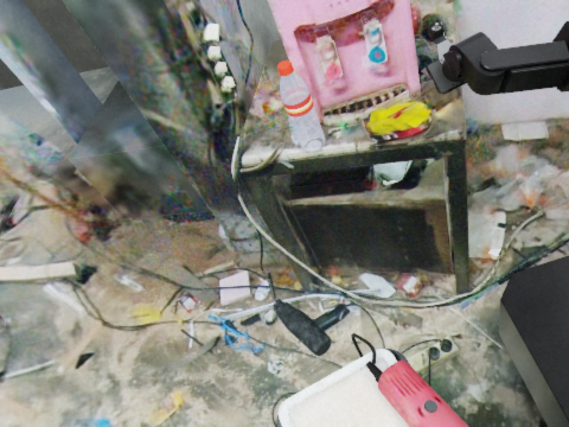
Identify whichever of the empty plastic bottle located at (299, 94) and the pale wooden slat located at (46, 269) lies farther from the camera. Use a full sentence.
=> Measured from the camera, the farther of the empty plastic bottle located at (299, 94) and the pale wooden slat located at (46, 269) is the pale wooden slat.
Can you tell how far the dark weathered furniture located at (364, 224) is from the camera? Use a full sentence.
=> The distance between the lens and the dark weathered furniture located at (364, 224) is 1.42 metres.
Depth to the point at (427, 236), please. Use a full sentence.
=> The range from the camera to the point at (427, 236) is 1.39 metres.
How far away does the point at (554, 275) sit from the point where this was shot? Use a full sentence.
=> In camera coordinates, the point at (554, 275) has a depth of 1.16 metres.
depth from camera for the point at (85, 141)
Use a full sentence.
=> Relative to the camera, the point at (85, 141) sits at a depth of 2.05 metres.
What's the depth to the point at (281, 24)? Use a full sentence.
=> From the lens, the point at (281, 24) is about 0.91 metres away.
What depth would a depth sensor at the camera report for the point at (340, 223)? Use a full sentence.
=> The depth at the point at (340, 223) is 1.44 metres.
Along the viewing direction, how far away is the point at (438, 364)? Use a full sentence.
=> In camera coordinates, the point at (438, 364) has a depth of 1.34 metres.
